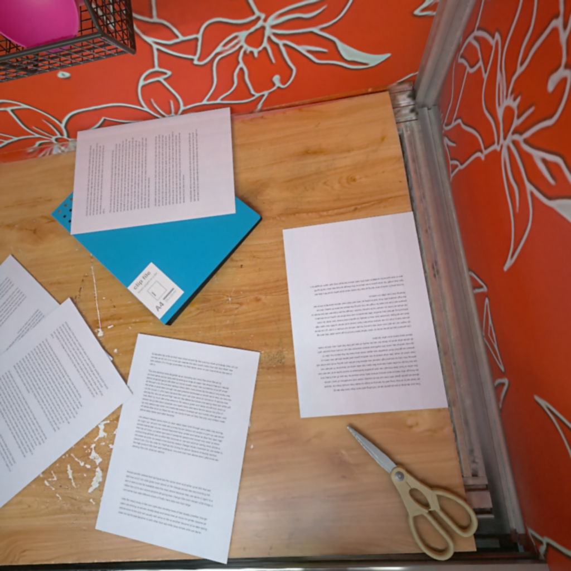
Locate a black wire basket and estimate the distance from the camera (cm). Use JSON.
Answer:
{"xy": [11, 55], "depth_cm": 29.8}

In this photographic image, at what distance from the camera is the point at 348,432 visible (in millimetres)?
496

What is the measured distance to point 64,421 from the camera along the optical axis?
55.6 centimetres

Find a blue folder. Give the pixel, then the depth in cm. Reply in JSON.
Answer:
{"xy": [172, 272], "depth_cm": 56.3}

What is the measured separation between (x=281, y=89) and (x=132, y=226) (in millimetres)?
354

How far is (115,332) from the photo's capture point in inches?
22.79

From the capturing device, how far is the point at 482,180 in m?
0.477

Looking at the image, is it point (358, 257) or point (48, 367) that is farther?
point (48, 367)

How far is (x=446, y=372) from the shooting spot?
515mm

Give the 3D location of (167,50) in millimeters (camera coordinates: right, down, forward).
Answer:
(-176, -350, 508)

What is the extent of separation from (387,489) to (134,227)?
56.8 cm

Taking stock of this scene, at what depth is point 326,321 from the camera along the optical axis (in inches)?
20.82

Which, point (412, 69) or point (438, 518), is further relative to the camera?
point (412, 69)

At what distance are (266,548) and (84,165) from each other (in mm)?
700

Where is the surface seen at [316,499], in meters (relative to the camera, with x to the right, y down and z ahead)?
(0.044, 0.304, 0.485)

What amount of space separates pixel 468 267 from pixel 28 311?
2.503 feet

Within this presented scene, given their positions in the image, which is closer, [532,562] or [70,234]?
[532,562]

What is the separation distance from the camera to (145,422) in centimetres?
53.9

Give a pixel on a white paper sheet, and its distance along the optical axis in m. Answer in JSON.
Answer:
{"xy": [378, 342], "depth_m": 0.512}

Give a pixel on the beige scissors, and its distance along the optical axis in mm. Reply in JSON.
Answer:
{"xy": [403, 478], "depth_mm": 465}

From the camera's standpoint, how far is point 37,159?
2.209ft
